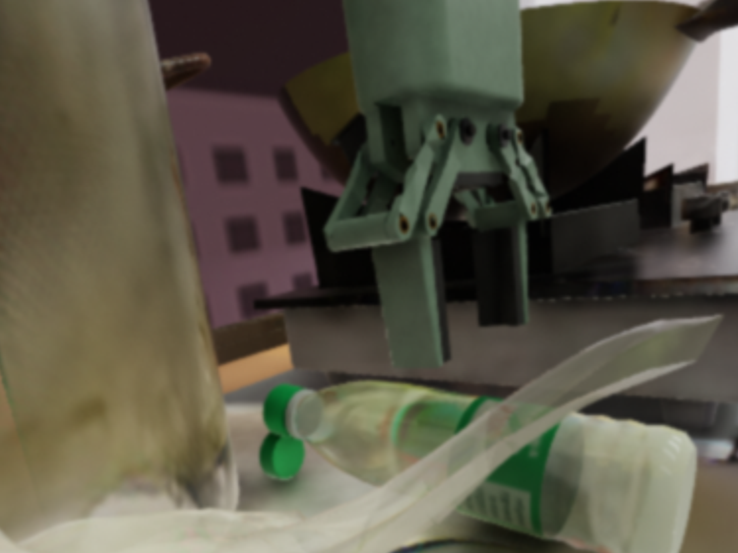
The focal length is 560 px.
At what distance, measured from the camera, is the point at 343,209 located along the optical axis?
0.724ft

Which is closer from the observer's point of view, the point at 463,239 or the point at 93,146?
the point at 93,146

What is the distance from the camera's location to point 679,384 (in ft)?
1.159

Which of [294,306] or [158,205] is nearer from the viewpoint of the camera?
[158,205]

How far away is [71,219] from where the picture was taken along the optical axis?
207 mm

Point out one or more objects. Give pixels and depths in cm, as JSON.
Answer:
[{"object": "dark wok", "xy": [597, 103], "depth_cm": 44.7}]

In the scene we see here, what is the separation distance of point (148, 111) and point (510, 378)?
0.301m

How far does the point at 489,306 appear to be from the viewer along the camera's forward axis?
0.299 metres

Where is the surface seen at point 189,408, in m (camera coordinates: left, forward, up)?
(0.087, 0.254, -0.064)

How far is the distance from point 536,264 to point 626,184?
228 millimetres

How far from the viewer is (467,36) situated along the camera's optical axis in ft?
0.772

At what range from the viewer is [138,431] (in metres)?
0.219

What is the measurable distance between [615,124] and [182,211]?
34.6 cm

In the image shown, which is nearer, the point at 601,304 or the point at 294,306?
the point at 601,304

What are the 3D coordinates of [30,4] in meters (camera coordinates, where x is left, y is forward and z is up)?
(0.119, 0.206, 0.091)

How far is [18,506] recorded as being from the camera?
17.8 centimetres

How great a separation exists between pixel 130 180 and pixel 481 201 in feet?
0.582

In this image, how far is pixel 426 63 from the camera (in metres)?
0.219
